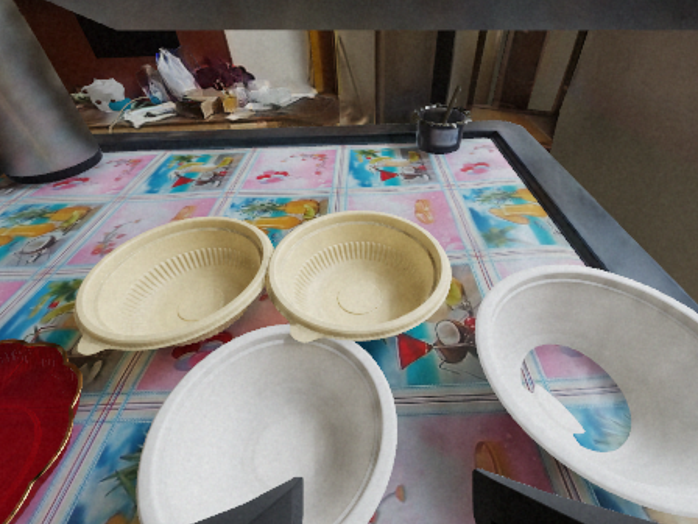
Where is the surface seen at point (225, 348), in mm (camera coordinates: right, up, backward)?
(-81, -58, -218)

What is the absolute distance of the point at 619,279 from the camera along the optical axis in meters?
0.222

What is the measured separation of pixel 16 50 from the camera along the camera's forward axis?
0.437 m

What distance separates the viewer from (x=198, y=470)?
0.619ft

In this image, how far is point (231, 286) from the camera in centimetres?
32.4

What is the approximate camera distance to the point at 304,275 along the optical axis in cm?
30.7

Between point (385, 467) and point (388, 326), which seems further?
point (388, 326)

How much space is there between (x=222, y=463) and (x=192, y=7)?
9.45 inches

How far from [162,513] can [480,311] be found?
7.97 inches

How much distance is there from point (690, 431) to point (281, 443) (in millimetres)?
249

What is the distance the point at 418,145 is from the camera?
21.29 inches

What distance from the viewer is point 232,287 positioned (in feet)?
1.057

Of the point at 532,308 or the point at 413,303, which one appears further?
the point at 413,303

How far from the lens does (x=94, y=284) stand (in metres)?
0.274

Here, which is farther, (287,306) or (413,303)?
(413,303)

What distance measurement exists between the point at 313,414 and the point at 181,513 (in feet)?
0.288

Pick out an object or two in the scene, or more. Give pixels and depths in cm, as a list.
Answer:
- cream bowl [147, 286]: 31.5 cm
- dark cylindrical container [441, 142]: 51.0 cm
- white bowl [676, 385]: 19.7 cm

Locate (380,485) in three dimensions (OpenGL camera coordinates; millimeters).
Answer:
(15, -108, -153)
